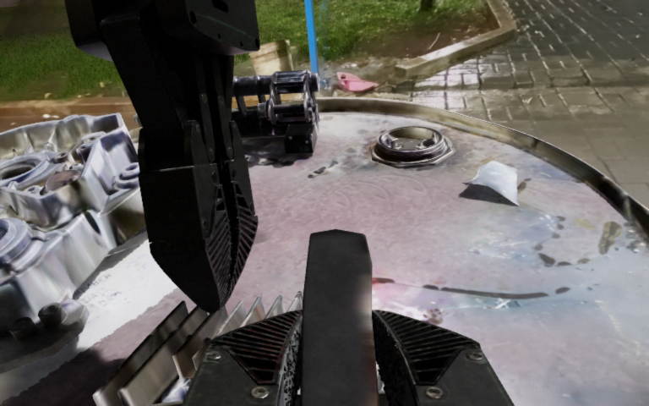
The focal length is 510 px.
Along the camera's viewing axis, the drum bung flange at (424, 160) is 472 millimetres out.
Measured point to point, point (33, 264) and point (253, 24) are 194 millimetres apart.
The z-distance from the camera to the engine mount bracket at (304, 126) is 531 millimetres.
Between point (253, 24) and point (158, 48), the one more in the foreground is point (158, 48).
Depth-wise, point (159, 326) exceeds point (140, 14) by 65 millimetres.
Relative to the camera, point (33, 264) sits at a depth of 307 millimetres.
